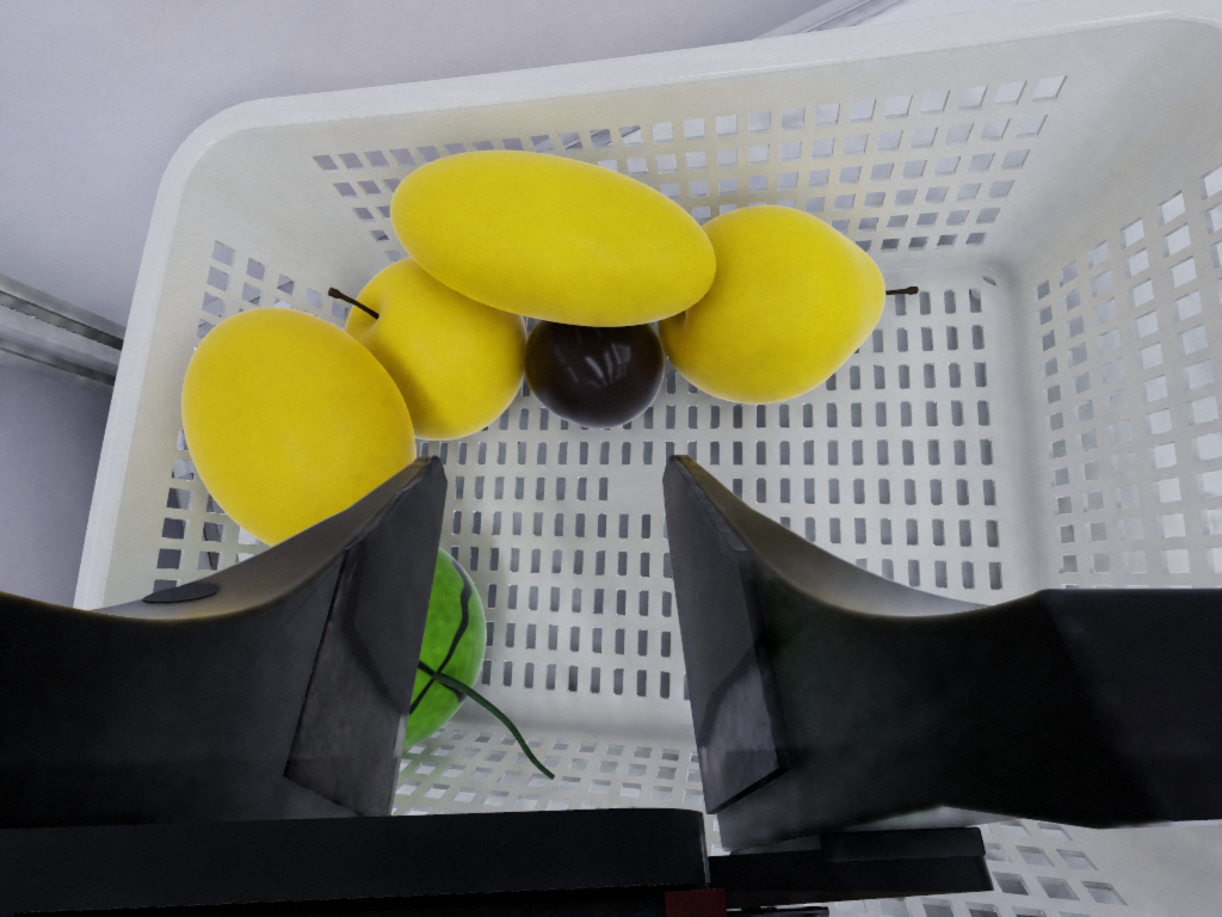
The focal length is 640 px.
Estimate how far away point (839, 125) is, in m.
0.207
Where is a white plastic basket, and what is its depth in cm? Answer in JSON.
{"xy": [254, 203], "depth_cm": 24.9}
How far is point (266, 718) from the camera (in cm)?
6.9
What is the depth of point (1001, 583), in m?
0.241
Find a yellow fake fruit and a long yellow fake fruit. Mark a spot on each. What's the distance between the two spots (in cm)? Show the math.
Yellow fake fruit: at (751, 313), depth ≈ 20.6 cm
Long yellow fake fruit: at (574, 227), depth ≈ 18.6 cm
Offset across the image ≈ 5.9 cm
Depth offset = 20.6 - 18.6 = 2.0 cm
Straight-line distance = √(offset across the image² + depth offset²) = √(5.9² + 2.0²) = 6.2 cm
